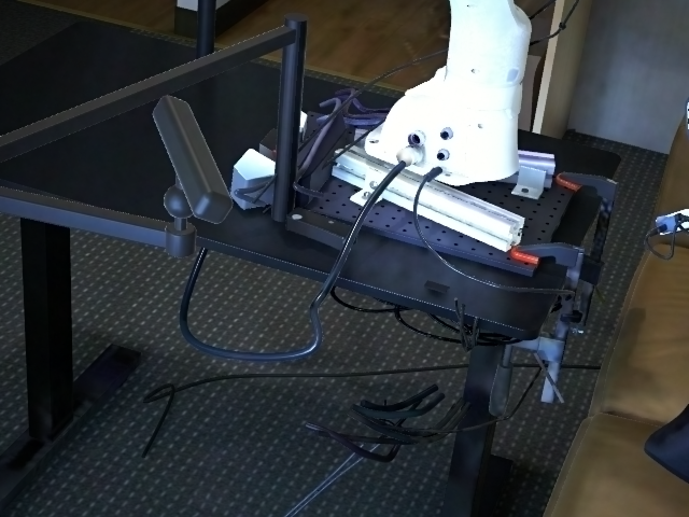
Question: how far away is the cable near <493, 285> from the camera in this shot
Give it in feet. Leave out the unit.
Answer: 5.6

Question: how far away is the point at <153, 172> from the camera in this shot
Give it in feet. Leave out the unit.
Answer: 6.5

Question: how far away is the point at <661, 324> from the camera in this shot
Give it in feet. Leave out the unit.
Answer: 7.5

Question: how far away is the point at <299, 439> from the camera in this shot
Give it in feet. Leave out the unit.
Answer: 8.7

Question: how far away is the point at <310, 98> from the camera in this shot
Give it in feet. Leave out the unit.
Answer: 7.4

Question: how far away is the point at <237, 495> from the camera in this shot
Give it in feet. Leave out the unit.
Answer: 8.2

Question: the depth at the point at <143, 240> in feet? Leave out the unit.
Answer: 4.2

Question: How far is it from the cable near <493, 285> over to the point at <310, 98> in feet? Leave out the unit.
Answer: 2.2

